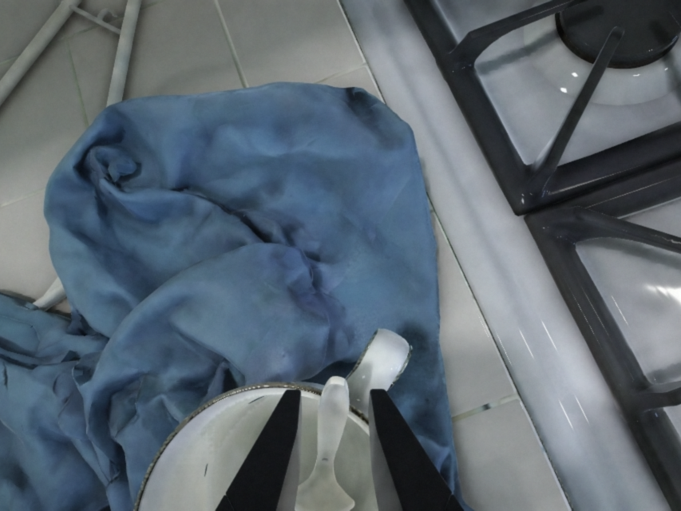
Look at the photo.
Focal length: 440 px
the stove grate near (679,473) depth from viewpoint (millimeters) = 222
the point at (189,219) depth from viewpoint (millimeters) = 264
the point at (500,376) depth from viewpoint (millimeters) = 239
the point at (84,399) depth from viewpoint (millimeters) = 194
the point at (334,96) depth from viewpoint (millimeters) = 256
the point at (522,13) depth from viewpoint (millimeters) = 273
